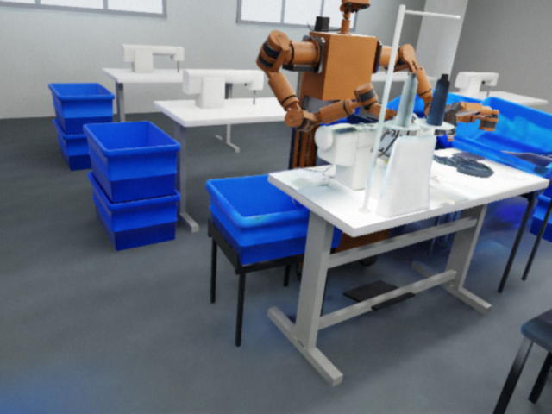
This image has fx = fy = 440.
Please report the distance between the lens and the sewing machine handwheel located at (326, 140).
(a) 2.92 meters
(b) 1.58 meters
(c) 0.46 meters
(d) 0.85 meters
b
Pick the farther one: the surface at (350, 65) or the white block located at (413, 179).
(a) the surface at (350, 65)
(b) the white block located at (413, 179)
a
Which is the more faraway one, the surface at (171, 166) or the dark thread cone located at (438, 116)?
(a) the dark thread cone located at (438, 116)
(b) the surface at (171, 166)
b
In three-dimensional space, how far apart are the surface at (350, 65) and the grey thread cone located at (406, 106)?
(a) 0.84 meters
(b) 0.41 meters
a
i need the depth for the white thread stand located at (397, 34)
(a) 1.80 meters
(b) 1.26 meters
b
How far away from the viewer does the grey thread cone located at (406, 106) sit?
(a) 1.33 meters
(b) 0.84 meters
a
